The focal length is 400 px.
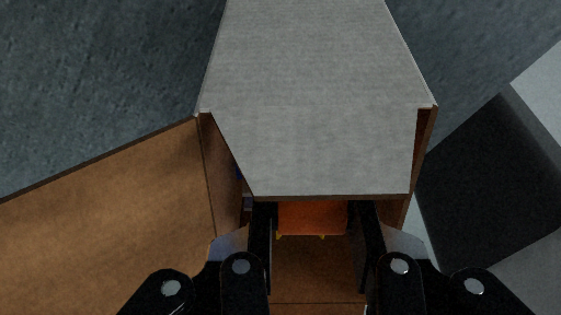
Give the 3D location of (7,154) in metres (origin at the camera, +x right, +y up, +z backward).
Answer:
(-0.235, 0.002, -0.348)

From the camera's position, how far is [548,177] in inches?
16.99

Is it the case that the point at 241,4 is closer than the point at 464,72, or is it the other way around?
the point at 241,4

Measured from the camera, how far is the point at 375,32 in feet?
0.598

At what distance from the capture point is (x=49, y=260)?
12.8 centimetres

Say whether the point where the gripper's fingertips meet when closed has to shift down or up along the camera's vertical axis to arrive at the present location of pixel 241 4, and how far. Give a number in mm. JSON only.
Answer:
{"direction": "up", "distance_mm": 94}

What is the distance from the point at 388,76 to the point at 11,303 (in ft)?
0.489

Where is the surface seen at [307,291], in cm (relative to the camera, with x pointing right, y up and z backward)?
(1.5, -7.7, -23.2)

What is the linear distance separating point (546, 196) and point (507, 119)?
129 mm

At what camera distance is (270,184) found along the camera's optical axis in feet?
0.377

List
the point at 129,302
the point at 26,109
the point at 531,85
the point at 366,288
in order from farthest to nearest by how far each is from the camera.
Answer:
1. the point at 531,85
2. the point at 26,109
3. the point at 366,288
4. the point at 129,302

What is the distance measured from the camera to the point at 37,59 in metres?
0.288

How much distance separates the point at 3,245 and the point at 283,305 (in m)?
0.148

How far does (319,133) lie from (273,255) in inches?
5.56

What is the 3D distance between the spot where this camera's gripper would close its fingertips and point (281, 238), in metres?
0.114

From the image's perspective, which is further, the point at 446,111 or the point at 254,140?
the point at 446,111

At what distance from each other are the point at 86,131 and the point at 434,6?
0.279 metres

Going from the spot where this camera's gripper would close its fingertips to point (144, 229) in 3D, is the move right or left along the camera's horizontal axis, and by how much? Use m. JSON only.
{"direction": "left", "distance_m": 0.061}

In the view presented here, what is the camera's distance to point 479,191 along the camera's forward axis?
491 mm

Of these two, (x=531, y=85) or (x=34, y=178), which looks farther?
(x=531, y=85)

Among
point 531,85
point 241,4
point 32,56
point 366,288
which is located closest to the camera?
point 366,288

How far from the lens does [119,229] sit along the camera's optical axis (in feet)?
0.462

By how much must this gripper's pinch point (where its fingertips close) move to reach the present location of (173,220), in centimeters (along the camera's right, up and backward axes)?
(-5.2, -1.1, -0.3)

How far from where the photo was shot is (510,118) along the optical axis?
51.2cm

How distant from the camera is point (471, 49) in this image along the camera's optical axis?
0.281 metres

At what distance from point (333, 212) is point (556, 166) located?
0.423m

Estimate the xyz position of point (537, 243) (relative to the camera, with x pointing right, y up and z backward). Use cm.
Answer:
(25.6, -8.6, -40.2)
